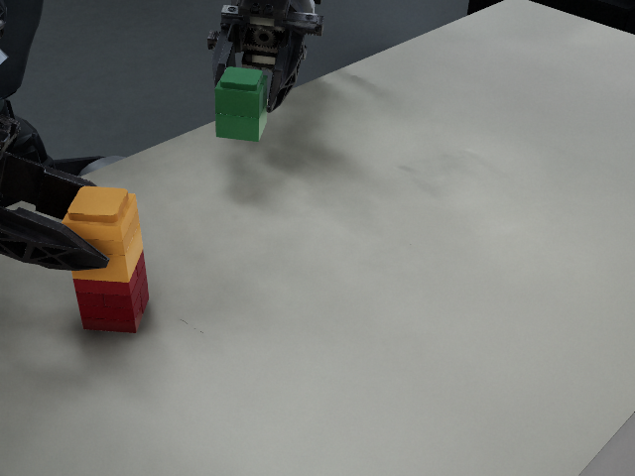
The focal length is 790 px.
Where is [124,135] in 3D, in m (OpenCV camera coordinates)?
(-0.535, -0.285, 2.182)

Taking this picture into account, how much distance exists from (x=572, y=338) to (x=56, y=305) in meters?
0.31

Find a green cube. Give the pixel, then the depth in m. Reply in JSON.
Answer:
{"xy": [246, 124], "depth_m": 0.564}

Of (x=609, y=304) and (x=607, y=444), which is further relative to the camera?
(x=609, y=304)

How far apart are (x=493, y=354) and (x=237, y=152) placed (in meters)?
0.27

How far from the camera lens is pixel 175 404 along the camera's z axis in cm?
41.7

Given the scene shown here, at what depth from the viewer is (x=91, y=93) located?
237.6 centimetres

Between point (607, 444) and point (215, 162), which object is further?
point (215, 162)

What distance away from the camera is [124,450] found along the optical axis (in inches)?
15.44

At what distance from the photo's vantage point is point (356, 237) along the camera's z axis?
0.54m

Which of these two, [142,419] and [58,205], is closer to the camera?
[142,419]

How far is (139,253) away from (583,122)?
0.42 meters

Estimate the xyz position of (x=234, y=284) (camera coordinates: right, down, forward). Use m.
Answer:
(-0.052, 0.029, 0.497)

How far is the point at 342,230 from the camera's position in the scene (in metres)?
0.55

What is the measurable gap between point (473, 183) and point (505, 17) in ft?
1.17

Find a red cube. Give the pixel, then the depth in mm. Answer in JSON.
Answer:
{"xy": [107, 297], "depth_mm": 443}

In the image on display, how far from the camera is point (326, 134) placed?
0.65 m

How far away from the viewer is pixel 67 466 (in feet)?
1.26

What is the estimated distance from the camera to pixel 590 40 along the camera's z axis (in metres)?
0.83

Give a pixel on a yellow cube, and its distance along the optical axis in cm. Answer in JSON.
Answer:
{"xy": [115, 209], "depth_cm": 41.6}
